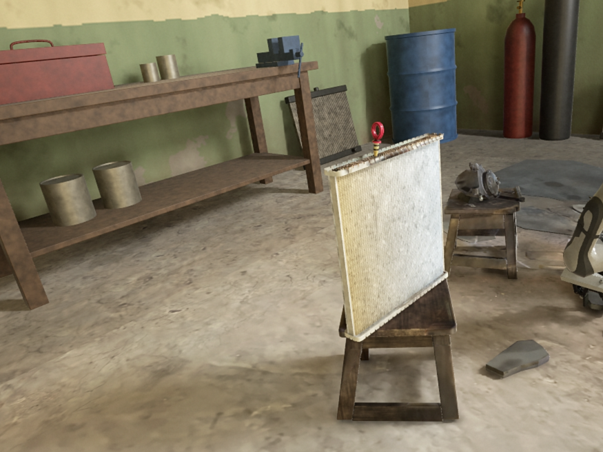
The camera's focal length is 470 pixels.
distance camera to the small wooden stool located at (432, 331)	1.01 metres
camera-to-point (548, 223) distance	2.02 metres
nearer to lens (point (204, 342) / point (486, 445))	point (486, 445)
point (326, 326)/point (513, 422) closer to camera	point (513, 422)
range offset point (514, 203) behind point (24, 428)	0.26 metres
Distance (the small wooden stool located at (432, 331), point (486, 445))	0.29 metres
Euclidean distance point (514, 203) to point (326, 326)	0.80 metres
